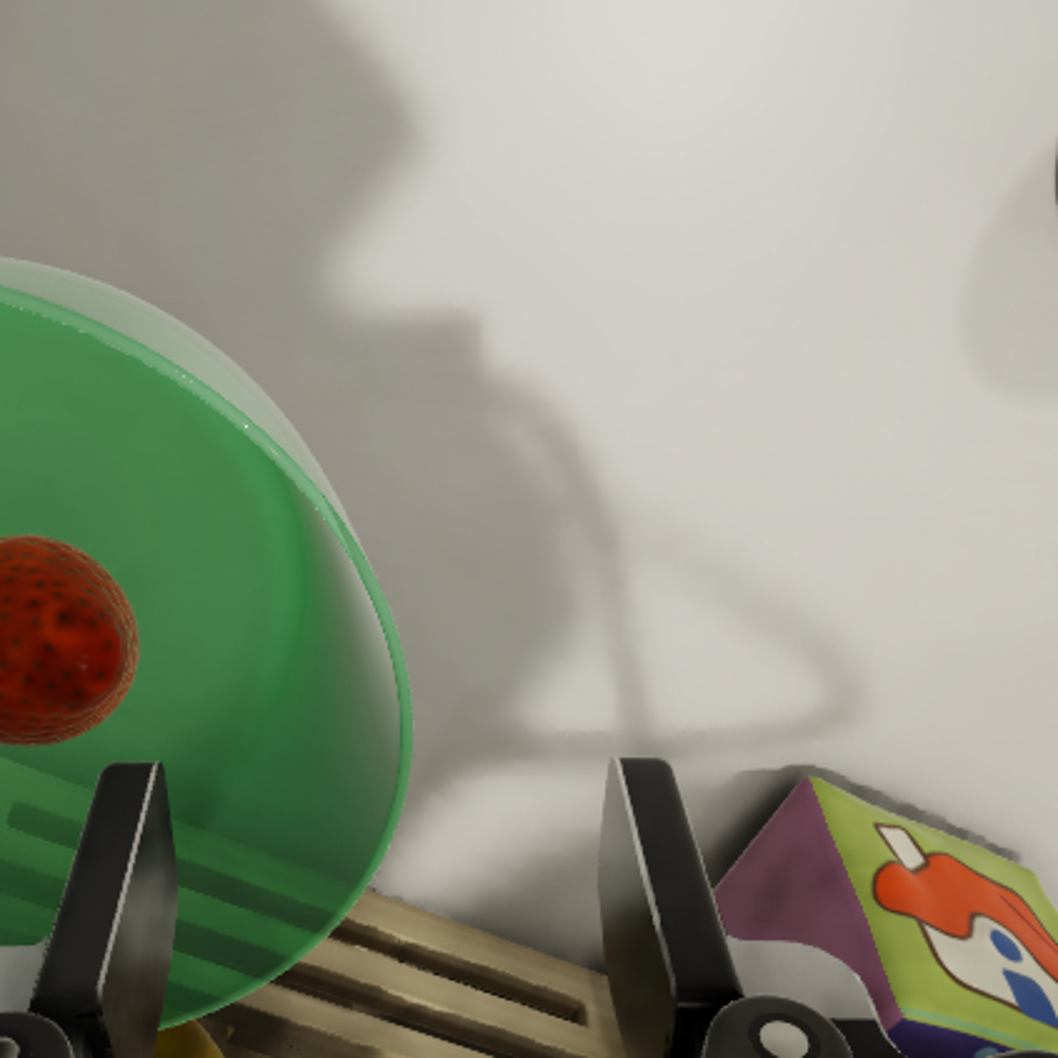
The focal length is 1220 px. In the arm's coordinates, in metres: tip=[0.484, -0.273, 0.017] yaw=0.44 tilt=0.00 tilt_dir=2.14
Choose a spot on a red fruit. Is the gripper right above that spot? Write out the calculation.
Red fruit: pixel (63, 656)
Spot straight below the gripper: (387, 617)
Offset right in the image ≈ -0.060 m
Offset up in the image ≈ -0.028 m
Image right, in the arm's axes = (cos(yaw), sin(yaw)) = (cos(0.44), sin(0.44)) = (0.905, 0.426)
Image up, in the arm's axes = (-sin(yaw), cos(yaw)) = (-0.426, 0.905)
Move = offset right × image right + offset up × image up = -0.060 × (0.905, 0.426) + (-0.028) × (-0.426, 0.905) = (-0.042, -0.051) m
New position = tip + move = (0.484, -0.273) + (-0.042, -0.051) = (0.442, -0.324) m
Length of the move = √((-0.042)² + (-0.051)²) = 0.066 m
Lined up (within 0.02 m)? 0.066 ≥ 0.02, so no
